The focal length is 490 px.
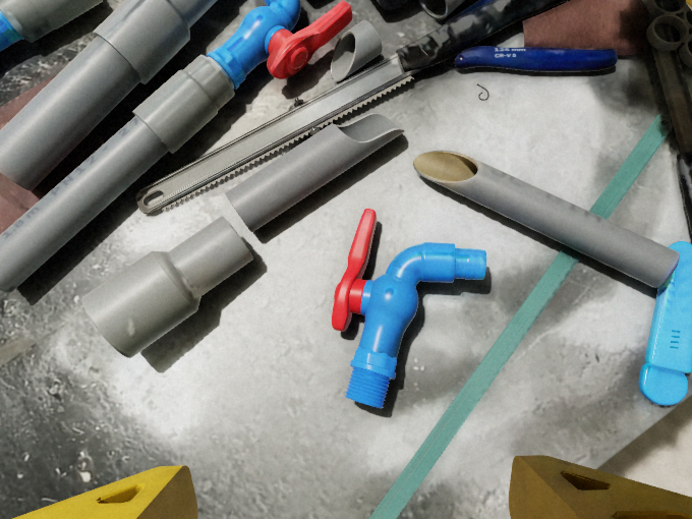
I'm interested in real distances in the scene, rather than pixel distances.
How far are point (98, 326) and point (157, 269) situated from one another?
0.039m

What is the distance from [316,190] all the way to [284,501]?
17.6 centimetres

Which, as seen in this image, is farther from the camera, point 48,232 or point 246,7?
point 246,7

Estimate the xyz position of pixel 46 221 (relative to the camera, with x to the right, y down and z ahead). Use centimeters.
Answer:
(-16.9, -2.2, 26.9)

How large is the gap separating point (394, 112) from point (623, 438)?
223mm

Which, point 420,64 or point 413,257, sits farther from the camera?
point 420,64

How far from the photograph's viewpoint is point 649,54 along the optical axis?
1.011 ft

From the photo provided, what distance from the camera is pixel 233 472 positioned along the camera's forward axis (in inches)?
10.24

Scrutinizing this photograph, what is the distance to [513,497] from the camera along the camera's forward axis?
89 millimetres

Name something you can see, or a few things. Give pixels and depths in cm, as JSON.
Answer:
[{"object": "blue elbow tap", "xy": [389, 307], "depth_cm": 24.9}, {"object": "pipe tap assembly", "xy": [168, 128], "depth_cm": 28.2}, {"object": "green strip", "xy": [522, 319], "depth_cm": 27.1}, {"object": "gray pipe", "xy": [636, 265], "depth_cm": 25.6}, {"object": "blue plastic handle", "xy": [667, 373], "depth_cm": 25.6}]

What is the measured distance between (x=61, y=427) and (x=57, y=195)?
0.132 meters

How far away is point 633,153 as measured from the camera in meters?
0.291

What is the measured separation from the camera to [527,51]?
0.302m

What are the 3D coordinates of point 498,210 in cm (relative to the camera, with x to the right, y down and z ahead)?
(8.5, -2.8, 27.5)

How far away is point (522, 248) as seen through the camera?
0.926 feet

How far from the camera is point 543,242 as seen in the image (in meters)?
0.283

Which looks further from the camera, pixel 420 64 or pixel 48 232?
pixel 420 64

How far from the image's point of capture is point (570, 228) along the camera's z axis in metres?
0.261
